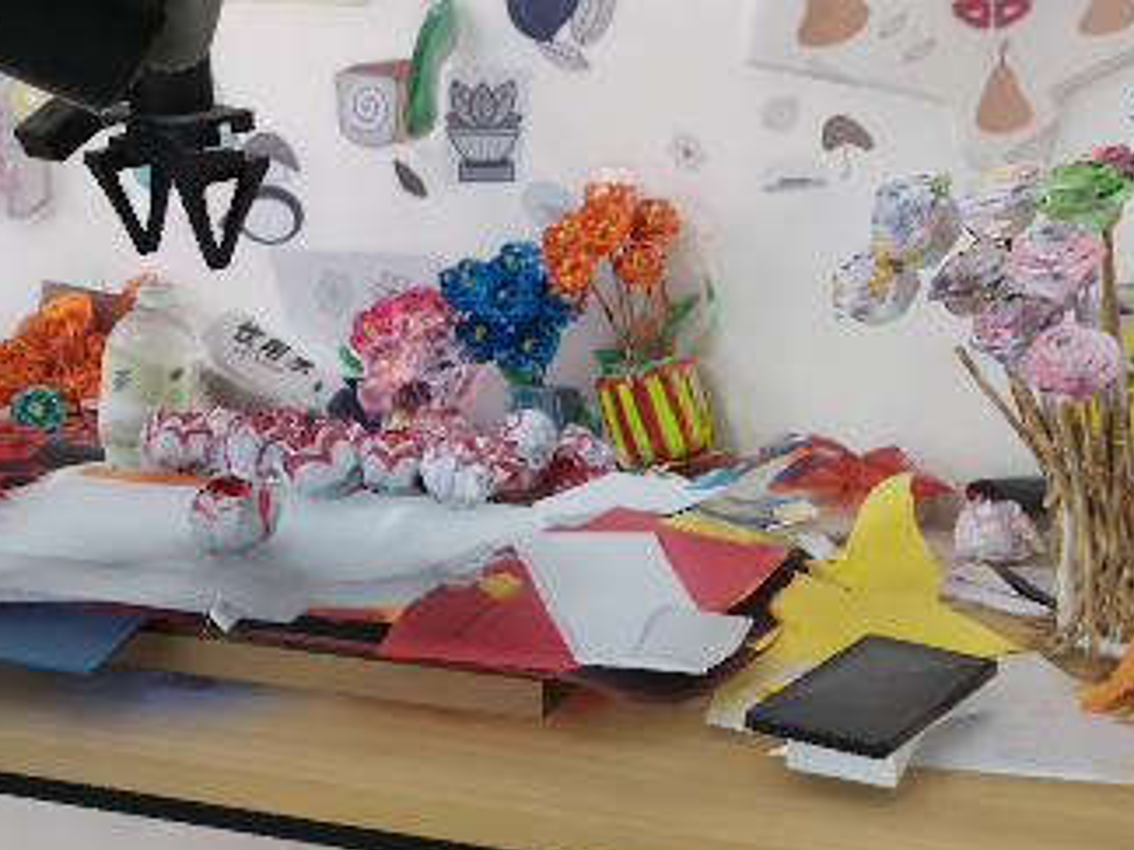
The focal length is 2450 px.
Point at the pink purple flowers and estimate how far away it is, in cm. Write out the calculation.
Location: (442, 351)
Endpoints: (360, 363), (482, 376)
Span in pixels = √((482 - 360)² + (376 - 363)²) = 123 px
Physical span ≈ 8.8 cm
Distance from the camera = focal length × physical span / span in pixels = 2450 × 8.8 / 123 = 175.3 cm
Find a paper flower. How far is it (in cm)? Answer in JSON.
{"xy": [176, 431], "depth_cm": 164.8}
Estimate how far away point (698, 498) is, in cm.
156.3
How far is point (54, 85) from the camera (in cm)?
96.0
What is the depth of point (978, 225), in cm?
137.2
